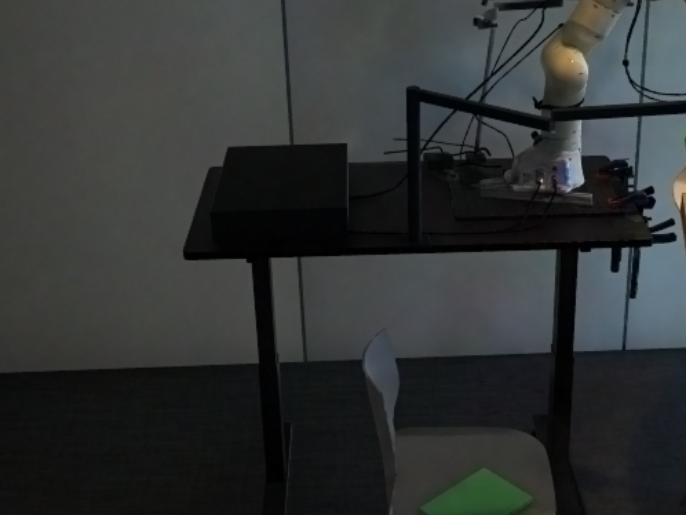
Q: Find the real distance, not the image one, between point (300, 230) and the chair at pixel (423, 453).
1. 39 cm
2. 22 cm
3. 71 cm
A: 3
Q: Can you measure point (277, 222) to point (583, 240)?
1. 162 cm
2. 79 cm
3. 38 cm
A: 2
Q: How far into the scene is the green rectangular slab at pixel (474, 511), counting from the camera?
1. 289 cm
2. 468 cm
A: 1
Q: From this vantage point, how far off is the chair at pixel (423, 453)?
1. 313 cm
2. 150 cm
A: 1
Q: Find the distance between point (474, 467) and the camera.
1. 555 cm
2. 307 cm
A: 2
Q: depth of point (300, 230)
1. 296 cm
2. 156 cm
3. 83 cm
A: 1
Q: What's the as-the-crow-flies distance from the green rectangular slab at pixel (474, 511) to point (606, 229)?
1. 16 cm
2. 47 cm
3. 80 cm
4. 27 cm
A: 3
Q: From the camera, how far is point (606, 229)?
1. 297 cm
2. 187 cm
A: 1
